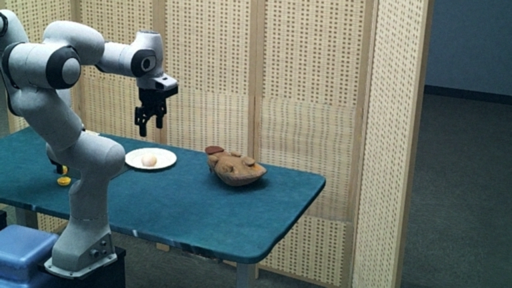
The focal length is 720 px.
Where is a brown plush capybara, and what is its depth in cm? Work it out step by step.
Position in the image: (246, 173)
Edges: (208, 157), (257, 178)
Size in the image = sqrt((257 - 208)**2 + (178 - 157)**2) = 53 px
True size ~ 20.2 cm
Distance = focal length * true size / size in the image = 720 * 20.2 / 53 = 274.4 cm
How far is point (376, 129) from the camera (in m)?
2.297
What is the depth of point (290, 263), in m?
3.353
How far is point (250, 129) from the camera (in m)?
3.210
